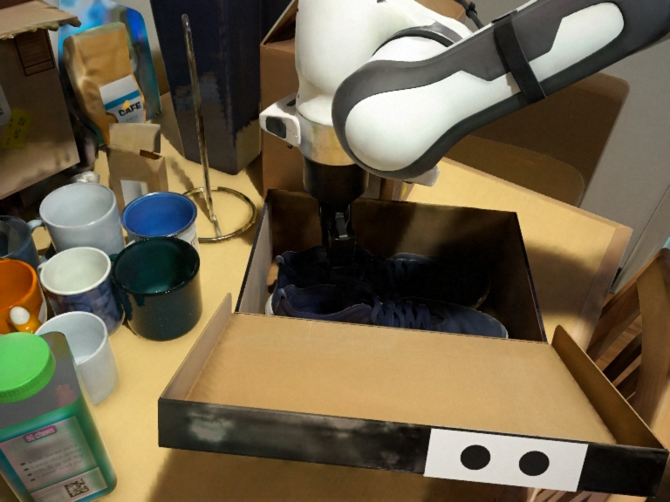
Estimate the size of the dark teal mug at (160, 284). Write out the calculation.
Actual size ~ 13.3 cm
Opposite edges: (145, 237), (179, 338)
Size in pixels = sqrt((179 - 145)**2 + (338 - 237)**2) = 107 px
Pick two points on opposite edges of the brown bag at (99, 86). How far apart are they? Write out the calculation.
Actual size ~ 9.4 cm
Opposite edges: (74, 93), (134, 77)
Size in pixels = sqrt((134 - 74)**2 + (93 - 77)**2) = 62 px
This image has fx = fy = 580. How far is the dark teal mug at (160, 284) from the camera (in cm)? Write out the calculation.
Depth = focal length * actual size / size in pixels = 580 * 13.3 / 107 = 72.1 cm
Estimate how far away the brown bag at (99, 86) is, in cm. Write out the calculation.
Depth = focal length * actual size / size in pixels = 580 * 9.4 / 62 = 87.9 cm
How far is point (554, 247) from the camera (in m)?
0.903
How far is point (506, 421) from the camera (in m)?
0.457
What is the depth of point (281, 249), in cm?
83.9
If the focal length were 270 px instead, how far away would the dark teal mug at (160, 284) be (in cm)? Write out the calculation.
Depth = focal length * actual size / size in pixels = 270 * 13.3 / 107 = 33.6 cm
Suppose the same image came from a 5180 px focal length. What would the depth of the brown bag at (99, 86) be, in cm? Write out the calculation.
Depth = focal length * actual size / size in pixels = 5180 * 9.4 / 62 = 785.4 cm
